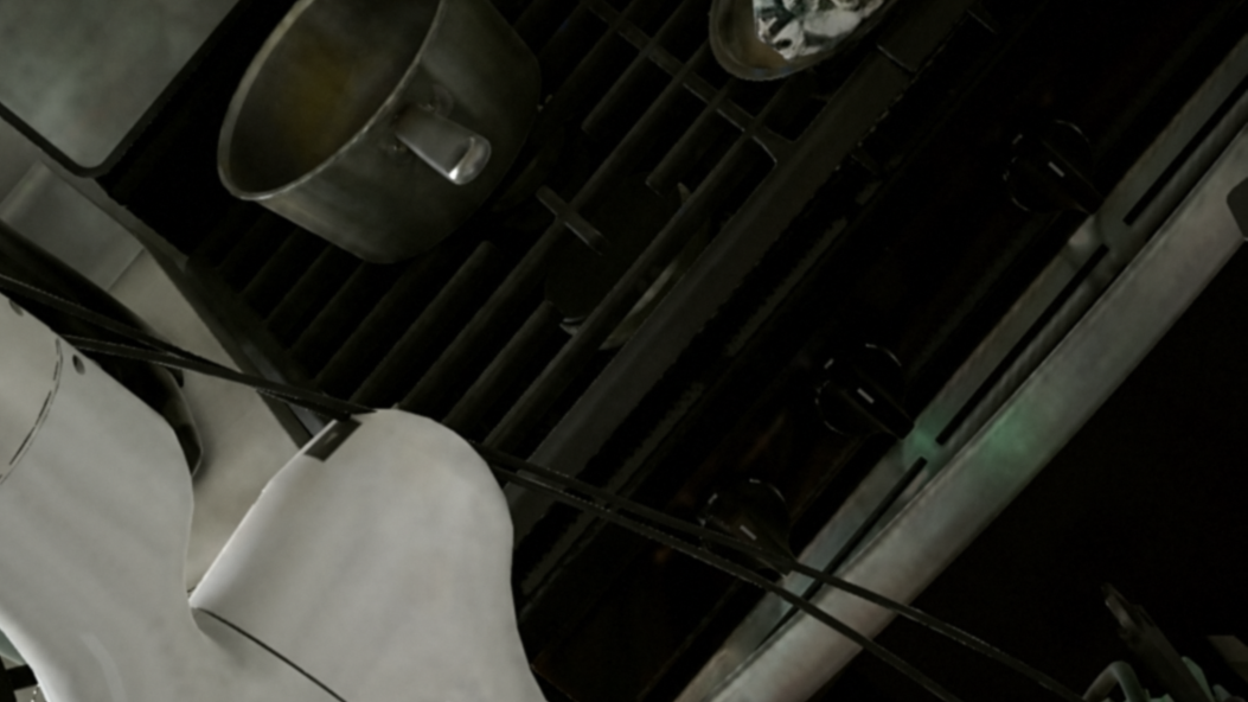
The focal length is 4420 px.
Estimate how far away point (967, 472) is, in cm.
236.4
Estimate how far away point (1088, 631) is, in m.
2.49
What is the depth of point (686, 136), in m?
2.44
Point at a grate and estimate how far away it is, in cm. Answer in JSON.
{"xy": [665, 324], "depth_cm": 234.0}
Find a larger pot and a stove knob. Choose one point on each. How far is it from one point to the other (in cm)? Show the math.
Larger pot: at (389, 142), depth ~ 251.1 cm
Stove knob: at (865, 371), depth ~ 235.8 cm
Gap in the image plane ~ 28.7 cm
Depth gap = 251.1 - 235.8 = 15.3 cm
Straight-line distance = sqrt(gap in the image plane**2 + depth gap**2) = sqrt(28.7**2 + 15.3**2) = 32.5 cm
